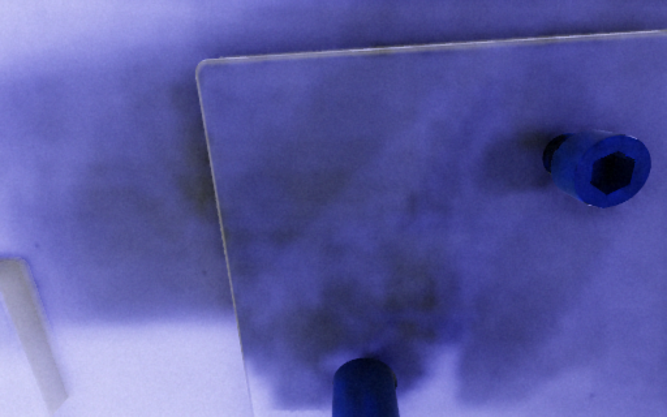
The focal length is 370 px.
Prompt: Need depth of the small blue fastener near (625, 160) from the camera. I need it in cm.
Response: 6.5 cm

Prompt: How much distance lies between the small blue fastener near (625, 160) and the point at (442, 306), point to point? I need it in cm.
Response: 4.8 cm

Prompt: What is the direct line distance between the point at (41, 357) and the point at (494, 284)? I need it in cm.
Response: 13.0 cm

Prompt: Which is nearest the camera out of the point at (474, 153) and the point at (219, 345)?
Response: The point at (474, 153)

